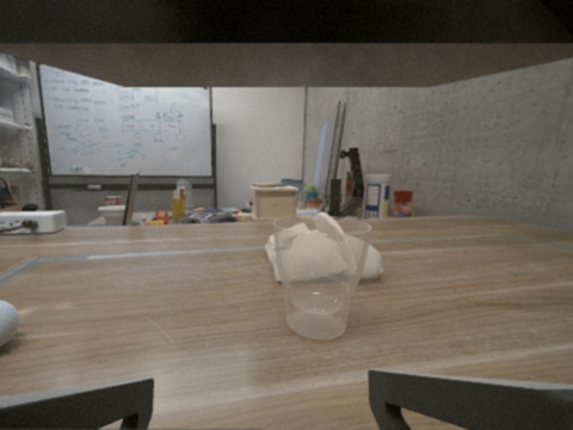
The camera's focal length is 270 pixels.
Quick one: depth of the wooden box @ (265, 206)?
Approx. 914mm
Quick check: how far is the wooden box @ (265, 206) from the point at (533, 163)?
Approx. 820mm
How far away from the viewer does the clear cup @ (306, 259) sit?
Approx. 238mm
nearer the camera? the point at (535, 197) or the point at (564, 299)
The point at (564, 299)
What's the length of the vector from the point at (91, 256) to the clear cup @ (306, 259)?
Approx. 429mm
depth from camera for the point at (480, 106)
Approx. 1075mm
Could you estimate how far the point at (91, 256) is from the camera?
Approx. 455mm
